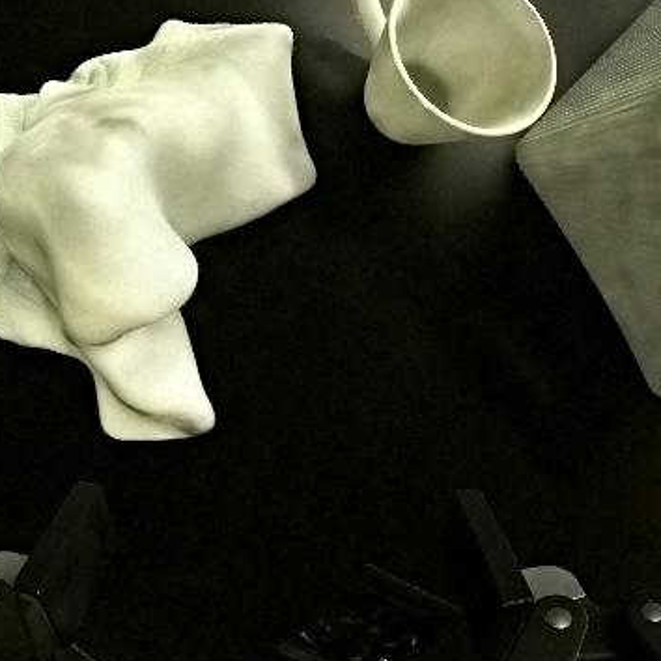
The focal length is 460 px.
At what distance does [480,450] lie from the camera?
1.102ft

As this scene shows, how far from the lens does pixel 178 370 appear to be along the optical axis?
0.255 metres

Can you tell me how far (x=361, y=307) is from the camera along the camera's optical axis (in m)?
0.293

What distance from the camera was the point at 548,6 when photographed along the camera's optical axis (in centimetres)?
25.6

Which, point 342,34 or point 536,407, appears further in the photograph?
point 536,407

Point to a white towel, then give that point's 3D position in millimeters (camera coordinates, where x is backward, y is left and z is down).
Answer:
(213, 118), at (-192, 55, -98)

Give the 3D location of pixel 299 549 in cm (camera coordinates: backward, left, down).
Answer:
(-33.8, 2.2, 17.7)

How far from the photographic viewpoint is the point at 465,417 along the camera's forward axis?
326 millimetres

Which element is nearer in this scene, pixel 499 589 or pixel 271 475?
pixel 499 589

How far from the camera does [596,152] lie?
185mm

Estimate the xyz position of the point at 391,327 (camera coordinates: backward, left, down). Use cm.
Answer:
(-30.0, -4.0, -0.2)

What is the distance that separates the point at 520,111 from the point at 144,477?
1.085 ft

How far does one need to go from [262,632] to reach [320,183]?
0.389 metres

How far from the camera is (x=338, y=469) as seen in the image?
32.2cm

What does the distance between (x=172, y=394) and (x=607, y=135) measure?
0.879 feet

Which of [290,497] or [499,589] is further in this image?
[290,497]

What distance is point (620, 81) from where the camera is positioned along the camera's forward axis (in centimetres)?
18.3

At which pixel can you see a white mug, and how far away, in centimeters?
[484,81], 22.0 centimeters

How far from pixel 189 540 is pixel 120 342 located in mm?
192
